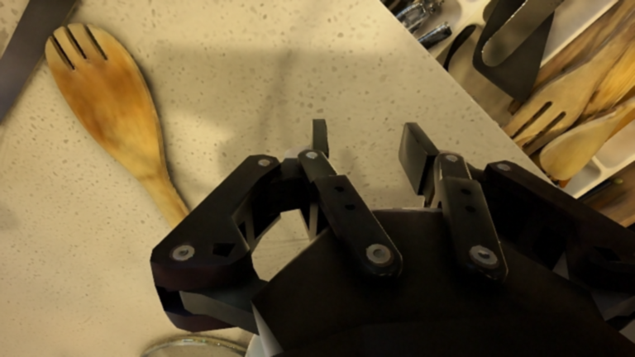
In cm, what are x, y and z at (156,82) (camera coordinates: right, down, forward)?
(-11.3, -6.8, 21.7)

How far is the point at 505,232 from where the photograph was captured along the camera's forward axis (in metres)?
0.120

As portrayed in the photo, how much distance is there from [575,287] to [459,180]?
4.1cm

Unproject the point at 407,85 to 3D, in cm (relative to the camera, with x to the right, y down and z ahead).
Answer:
(6.3, -6.6, 21.8)

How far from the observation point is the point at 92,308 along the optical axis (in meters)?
0.347

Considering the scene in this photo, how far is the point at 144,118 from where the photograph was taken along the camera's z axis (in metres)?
0.221

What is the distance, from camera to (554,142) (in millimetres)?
314

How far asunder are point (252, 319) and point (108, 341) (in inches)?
16.68

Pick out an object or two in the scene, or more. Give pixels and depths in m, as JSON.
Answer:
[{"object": "wooden utensil", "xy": [128, 125], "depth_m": 0.224}, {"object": "slotted wooden spatula", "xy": [565, 88], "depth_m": 0.307}, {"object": "wooden spoon", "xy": [579, 140], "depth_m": 0.326}]

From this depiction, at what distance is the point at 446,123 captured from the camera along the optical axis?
0.233 meters

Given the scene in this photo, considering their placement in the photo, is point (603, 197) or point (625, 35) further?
point (603, 197)

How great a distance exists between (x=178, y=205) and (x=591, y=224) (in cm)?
25.8

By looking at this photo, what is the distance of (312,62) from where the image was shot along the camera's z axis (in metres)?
0.210

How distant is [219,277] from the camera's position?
0.251 ft

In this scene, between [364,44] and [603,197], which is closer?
[364,44]

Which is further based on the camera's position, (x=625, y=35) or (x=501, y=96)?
(x=501, y=96)

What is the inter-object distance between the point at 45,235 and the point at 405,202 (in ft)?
1.100

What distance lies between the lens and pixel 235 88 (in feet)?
0.718
